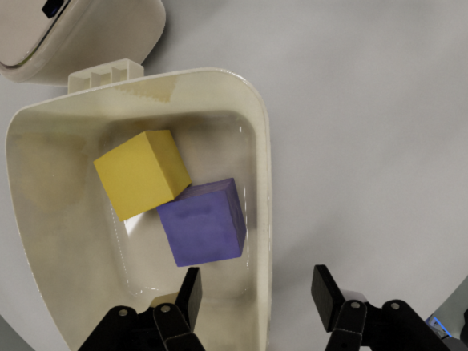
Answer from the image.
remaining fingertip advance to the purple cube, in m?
~0.055 m
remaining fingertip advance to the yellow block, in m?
~0.056 m
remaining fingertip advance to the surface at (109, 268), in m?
~0.095 m
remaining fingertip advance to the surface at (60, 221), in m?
~0.039 m
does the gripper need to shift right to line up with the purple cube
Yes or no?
no
